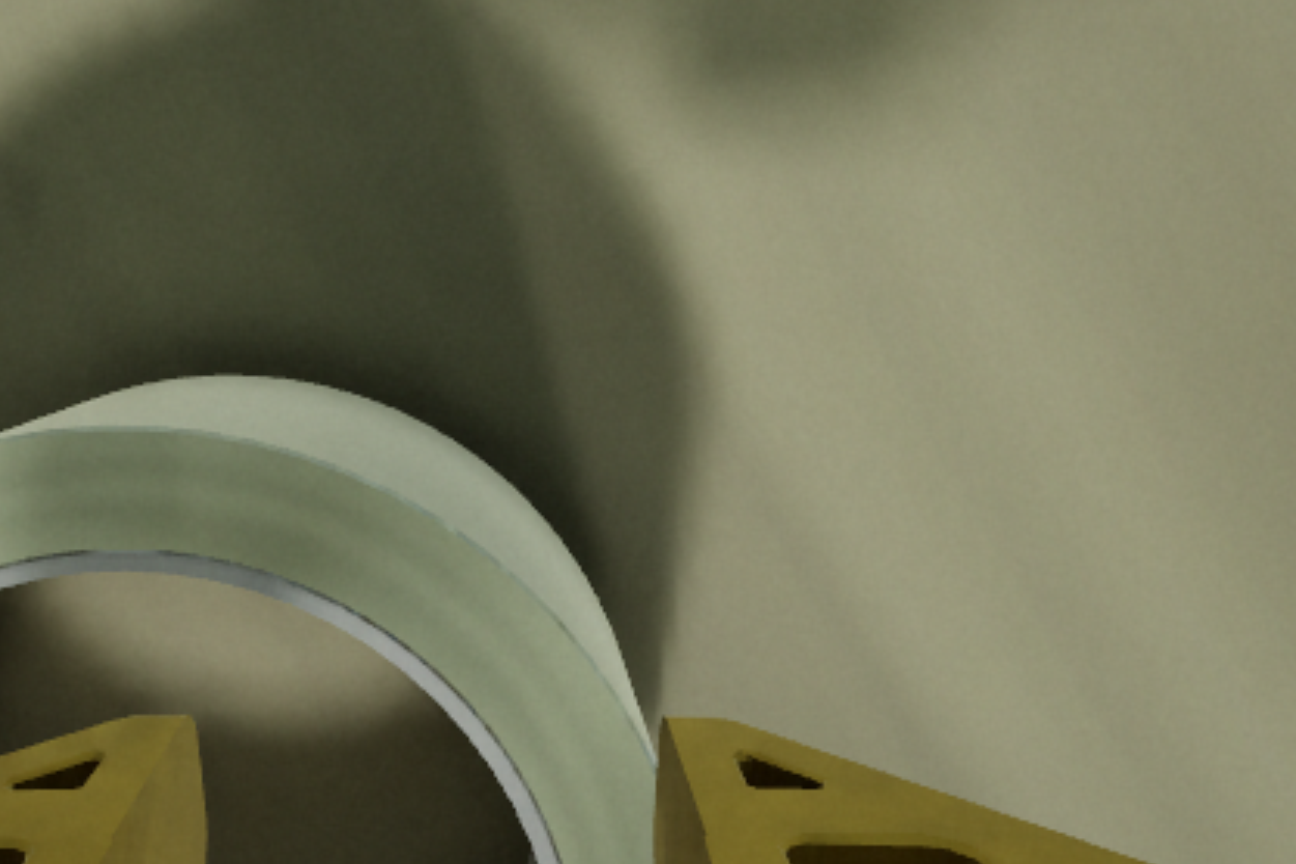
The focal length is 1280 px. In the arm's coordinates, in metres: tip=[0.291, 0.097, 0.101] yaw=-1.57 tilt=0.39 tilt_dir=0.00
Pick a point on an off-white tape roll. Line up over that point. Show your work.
Off-white tape roll: at (492, 638)
Where the gripper would land: (438, 684)
Gap right in the image: about 0.005 m
Gap up in the image: about 0.004 m
Image right, in the arm's axes = (cos(yaw), sin(yaw)) = (cos(-1.57), sin(-1.57)) = (0.001, -1.000)
Image up, in the arm's axes = (-sin(yaw), cos(yaw)) = (1.000, 0.001)
Move = gap right * image right + gap up * image up = 0.005 * (0.001, -1.000) + 0.004 * (1.000, 0.001) = (0.004, -0.005) m
New position = tip + move = (0.291, 0.097) + (0.004, -0.005) = (0.295, 0.092) m
Length of the move = sqrt(0.004^2 + (-0.005)^2) = 0.006 m
Lined up to begin with (within 0.02 m)? 0.006 < 0.02, so yes
